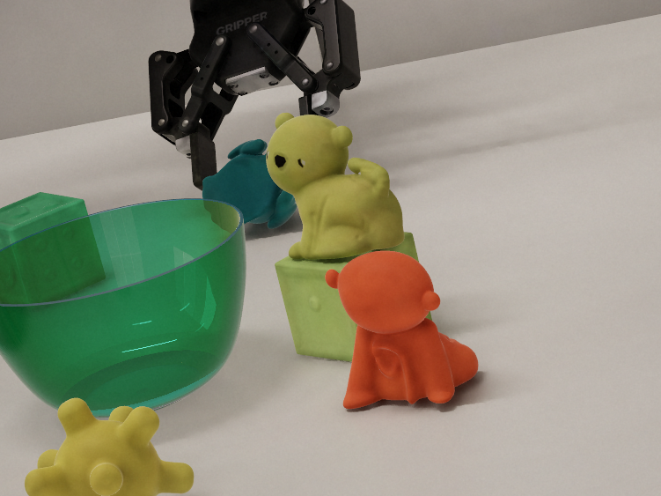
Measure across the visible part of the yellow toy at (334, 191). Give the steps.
Physical size ≈ 7.9 cm
Edges: (316, 115), (351, 256)
Size in the image = √((351 − 316)² + (256 − 115)²) = 145 px
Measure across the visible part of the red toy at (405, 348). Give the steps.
Physical size ≈ 7.7 cm
Edges: (391, 251), (413, 403)
Size in the image = √((413 − 391)² + (403 − 251)²) = 154 px
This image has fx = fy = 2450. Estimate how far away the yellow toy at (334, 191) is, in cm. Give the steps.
Depth = focal length × physical size / size in the image = 2450 × 7.9 / 145 = 133.5 cm
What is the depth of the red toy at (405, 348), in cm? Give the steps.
Depth = focal length × physical size / size in the image = 2450 × 7.7 / 154 = 122.5 cm
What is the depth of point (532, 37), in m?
1.880
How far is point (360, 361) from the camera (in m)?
1.222
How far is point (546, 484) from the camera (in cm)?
109.5
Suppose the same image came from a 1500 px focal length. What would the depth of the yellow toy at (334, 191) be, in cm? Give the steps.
Depth = focal length × physical size / size in the image = 1500 × 7.9 / 145 = 81.7 cm
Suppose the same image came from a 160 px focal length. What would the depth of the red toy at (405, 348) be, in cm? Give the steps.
Depth = focal length × physical size / size in the image = 160 × 7.7 / 154 = 8.0 cm
